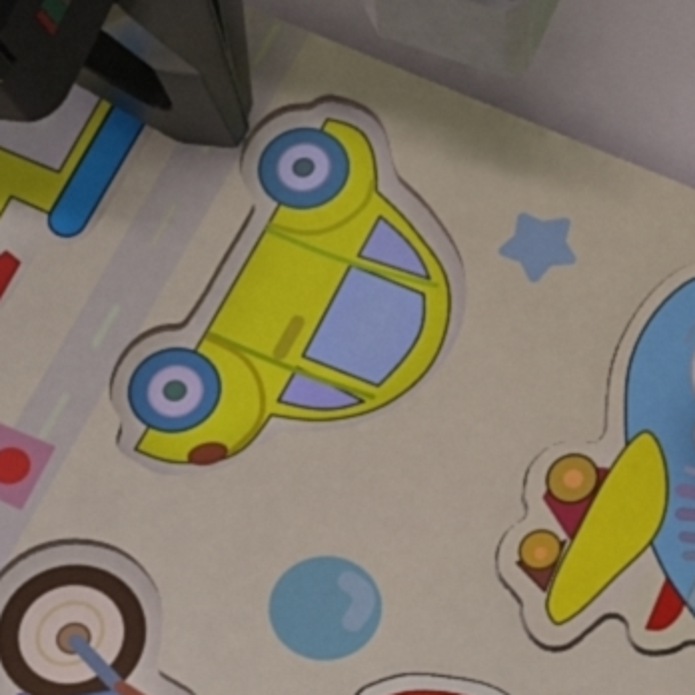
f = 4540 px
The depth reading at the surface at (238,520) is 77.7cm.
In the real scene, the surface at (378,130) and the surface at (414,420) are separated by 5.8cm, point to point.
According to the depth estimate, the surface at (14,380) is 79.1cm from the camera.
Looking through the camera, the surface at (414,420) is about 78.3cm away.
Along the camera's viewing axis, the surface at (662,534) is 77.1cm out.
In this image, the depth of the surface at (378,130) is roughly 81.0cm.
